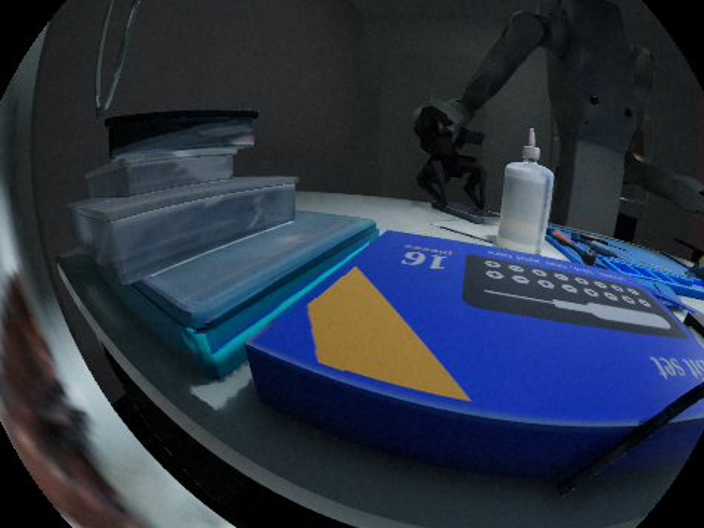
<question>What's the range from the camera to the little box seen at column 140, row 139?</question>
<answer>Roughly 4.5 in.</answer>
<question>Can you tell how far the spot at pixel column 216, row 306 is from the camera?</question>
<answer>Roughly 3.3 in.</answer>
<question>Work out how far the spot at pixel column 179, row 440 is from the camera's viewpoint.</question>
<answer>Roughly 14.5 in.</answer>
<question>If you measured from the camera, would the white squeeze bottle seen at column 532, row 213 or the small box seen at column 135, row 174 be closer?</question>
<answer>The small box.</answer>
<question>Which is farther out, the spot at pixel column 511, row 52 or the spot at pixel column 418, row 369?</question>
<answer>The spot at pixel column 511, row 52.</answer>
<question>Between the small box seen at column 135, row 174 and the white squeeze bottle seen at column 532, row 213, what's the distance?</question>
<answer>Roughly 13.2 in.</answer>
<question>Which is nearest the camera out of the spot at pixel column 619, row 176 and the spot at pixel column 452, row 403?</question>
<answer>The spot at pixel column 452, row 403.</answer>
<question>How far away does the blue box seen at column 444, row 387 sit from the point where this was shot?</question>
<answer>Roughly 2.3 in.</answer>
